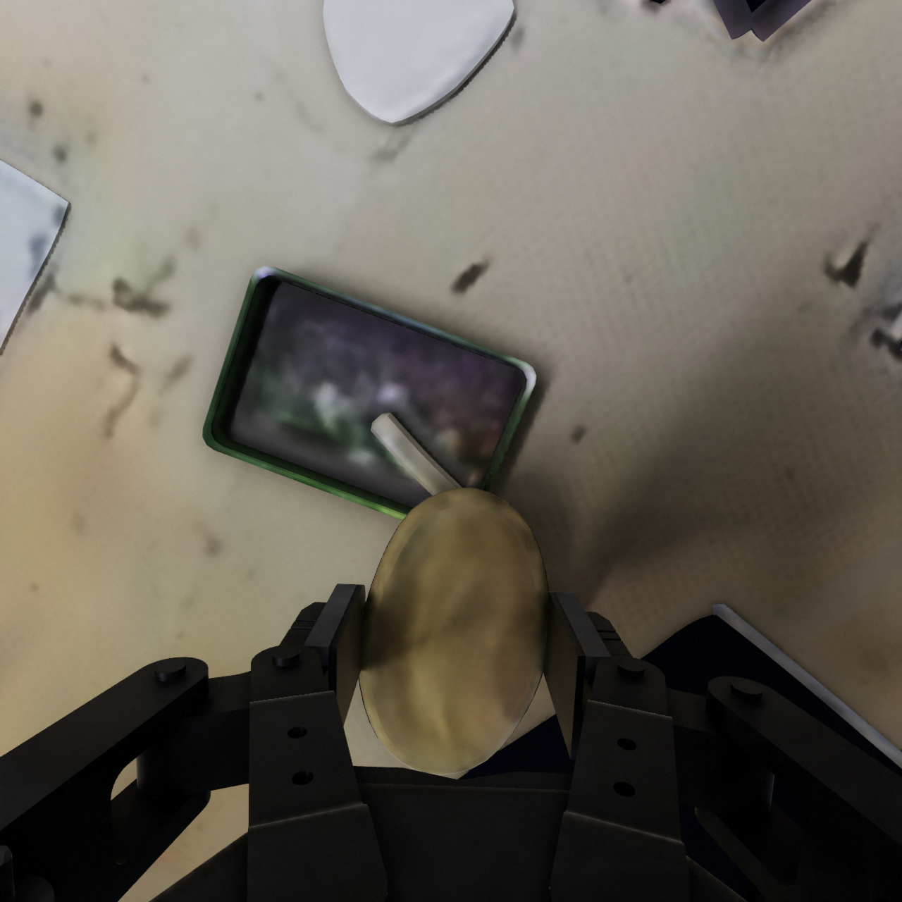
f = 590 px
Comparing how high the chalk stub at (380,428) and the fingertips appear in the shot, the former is higher.
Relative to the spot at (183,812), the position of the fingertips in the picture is higher.
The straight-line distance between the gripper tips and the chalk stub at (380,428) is 6.1cm.
